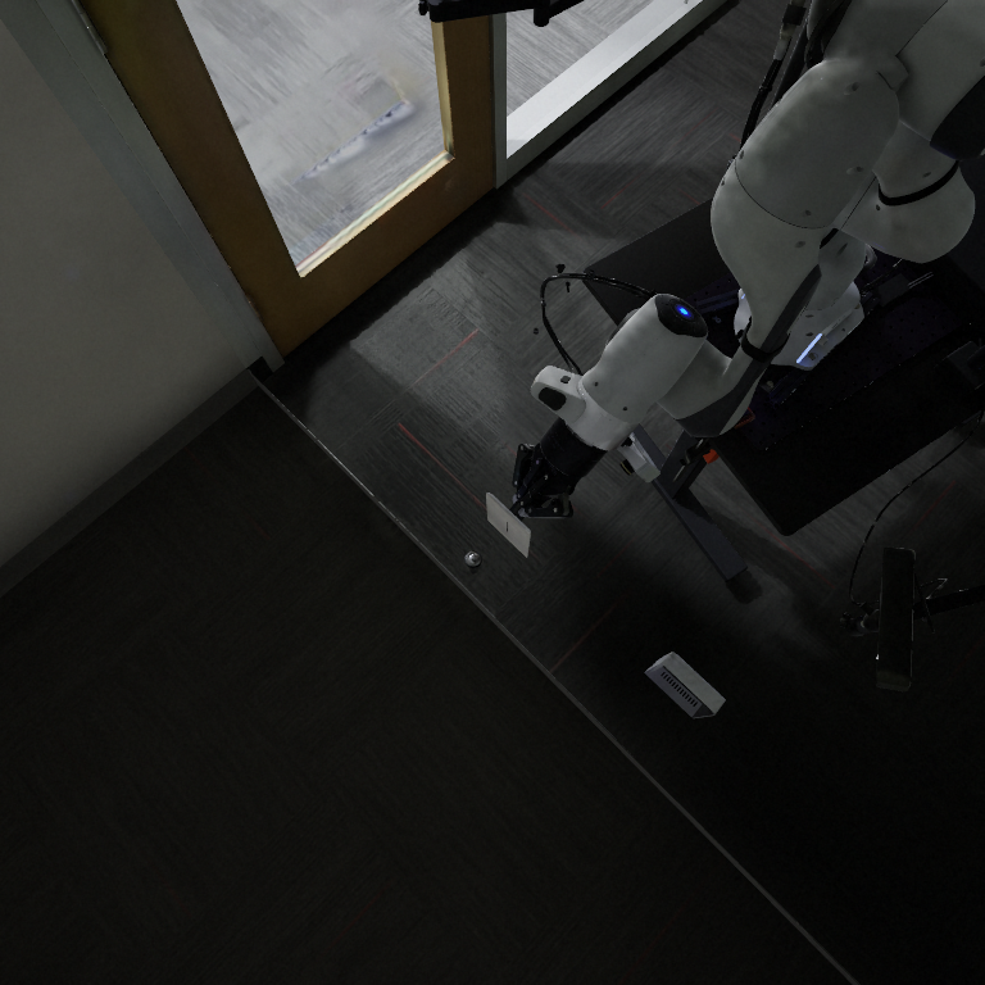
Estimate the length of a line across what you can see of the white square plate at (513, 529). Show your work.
Real size ≈ 8.0 cm
Endpoints: (486, 503), (529, 544)
Size in pixels = √((529 − 486)² + (544 − 503)²) = 59 px
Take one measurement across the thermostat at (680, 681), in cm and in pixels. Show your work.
Real size ≈ 8.7 cm
Endpoints: (657, 660), (714, 714)
Size in pixels = √((714 − 657)² + (714 − 660)²) = 79 px
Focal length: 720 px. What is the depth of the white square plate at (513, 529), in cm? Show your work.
Distance = focal length × real size ÷ size in pixels = 720 × 8.0 ÷ 59 = 97.6 cm
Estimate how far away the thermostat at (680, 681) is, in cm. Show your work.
Distance = focal length × real size ÷ size in pixels = 720 × 8.7 ÷ 79 = 79.3 cm
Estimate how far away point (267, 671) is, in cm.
195.1
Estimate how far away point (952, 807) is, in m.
1.81
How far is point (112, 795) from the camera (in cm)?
185.7
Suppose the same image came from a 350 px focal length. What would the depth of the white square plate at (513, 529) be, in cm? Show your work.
Distance = focal length × real size ÷ size in pixels = 350 × 8.0 ÷ 59 = 47.5 cm
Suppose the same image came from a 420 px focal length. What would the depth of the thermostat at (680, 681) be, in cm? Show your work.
Distance = focal length × real size ÷ size in pixels = 420 × 8.7 ÷ 79 = 46.3 cm
